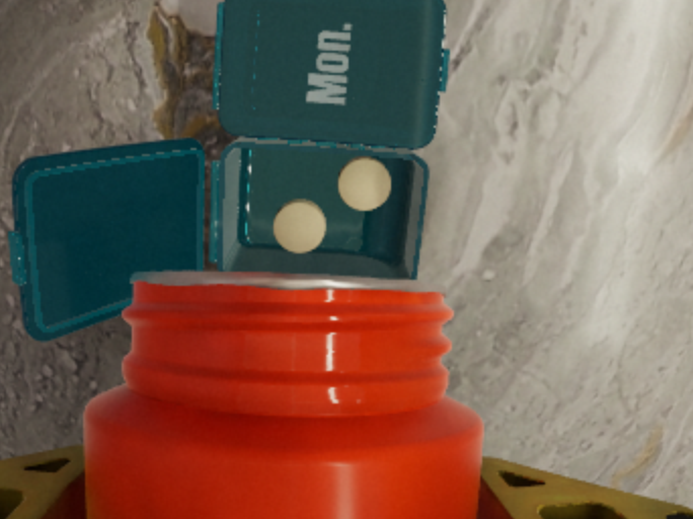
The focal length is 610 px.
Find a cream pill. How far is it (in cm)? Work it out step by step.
Pixel: (296, 238)
Edges: (299, 199), (299, 252)
Size in pixels = 252 - 199 = 53 px
Actual size ≈ 1.1 cm
Distance = focal length * actual size / size in pixels = 610 * 1.1 / 53 = 12.7 cm
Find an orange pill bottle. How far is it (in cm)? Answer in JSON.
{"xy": [300, 440], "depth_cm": 5.6}
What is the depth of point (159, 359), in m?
0.065
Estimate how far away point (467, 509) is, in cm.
6.6
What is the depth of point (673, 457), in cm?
15.7
